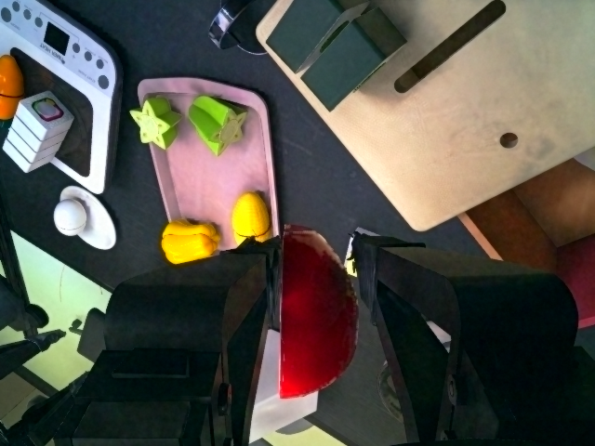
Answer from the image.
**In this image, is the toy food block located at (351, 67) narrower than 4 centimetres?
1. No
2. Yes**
2

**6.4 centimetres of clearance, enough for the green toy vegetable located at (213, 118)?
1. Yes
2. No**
1

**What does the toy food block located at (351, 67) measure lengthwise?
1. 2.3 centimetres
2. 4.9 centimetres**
2

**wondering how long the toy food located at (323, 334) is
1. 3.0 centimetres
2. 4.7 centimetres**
2

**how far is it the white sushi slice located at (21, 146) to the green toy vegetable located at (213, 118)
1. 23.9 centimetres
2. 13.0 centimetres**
1

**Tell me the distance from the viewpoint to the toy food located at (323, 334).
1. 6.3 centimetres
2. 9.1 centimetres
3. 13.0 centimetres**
3

